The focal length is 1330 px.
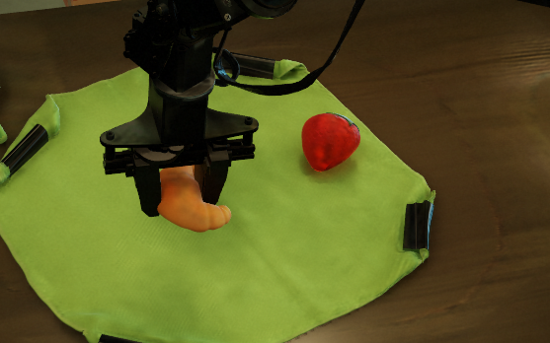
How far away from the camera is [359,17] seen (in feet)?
3.786

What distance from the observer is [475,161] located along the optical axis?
3.388ft

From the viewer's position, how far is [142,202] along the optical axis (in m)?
0.859

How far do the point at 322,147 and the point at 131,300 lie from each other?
0.632ft

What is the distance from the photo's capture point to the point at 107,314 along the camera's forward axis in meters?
0.884

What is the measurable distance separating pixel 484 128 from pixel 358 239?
6.66 inches

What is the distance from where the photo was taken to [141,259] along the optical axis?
0.925m

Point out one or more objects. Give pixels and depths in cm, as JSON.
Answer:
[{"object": "red strawberry", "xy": [327, 141], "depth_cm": 99.0}]

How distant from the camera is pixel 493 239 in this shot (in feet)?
3.193

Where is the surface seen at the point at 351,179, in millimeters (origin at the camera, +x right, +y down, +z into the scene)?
(57, 6, 1002)

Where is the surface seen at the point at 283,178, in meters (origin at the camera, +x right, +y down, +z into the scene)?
(0.007, 0.006, 0.997)

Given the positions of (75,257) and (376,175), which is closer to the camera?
(75,257)

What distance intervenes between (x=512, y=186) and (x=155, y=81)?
33.7 cm

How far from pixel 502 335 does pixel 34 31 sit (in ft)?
1.527

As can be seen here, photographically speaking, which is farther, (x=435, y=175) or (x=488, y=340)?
(x=435, y=175)

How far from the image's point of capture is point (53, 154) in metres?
0.995

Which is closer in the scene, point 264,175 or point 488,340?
point 488,340

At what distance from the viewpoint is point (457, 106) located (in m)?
1.078
